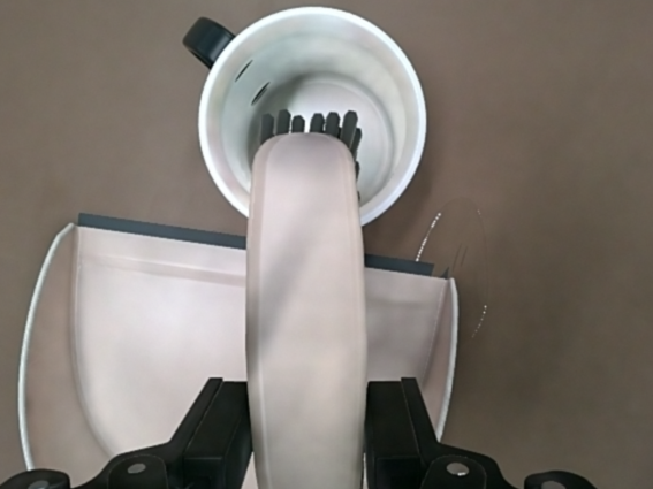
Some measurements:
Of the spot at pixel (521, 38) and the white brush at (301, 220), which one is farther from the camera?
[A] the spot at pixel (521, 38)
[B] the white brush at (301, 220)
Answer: A
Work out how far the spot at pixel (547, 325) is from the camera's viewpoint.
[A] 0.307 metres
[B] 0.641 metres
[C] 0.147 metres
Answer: A
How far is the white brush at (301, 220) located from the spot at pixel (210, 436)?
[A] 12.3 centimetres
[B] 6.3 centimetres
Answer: B
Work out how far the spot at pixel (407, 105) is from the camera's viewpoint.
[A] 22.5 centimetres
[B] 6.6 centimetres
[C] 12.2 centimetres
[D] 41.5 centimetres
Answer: A
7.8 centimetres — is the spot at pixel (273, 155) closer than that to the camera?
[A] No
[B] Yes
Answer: A
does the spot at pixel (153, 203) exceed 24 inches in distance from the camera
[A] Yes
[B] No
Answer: B
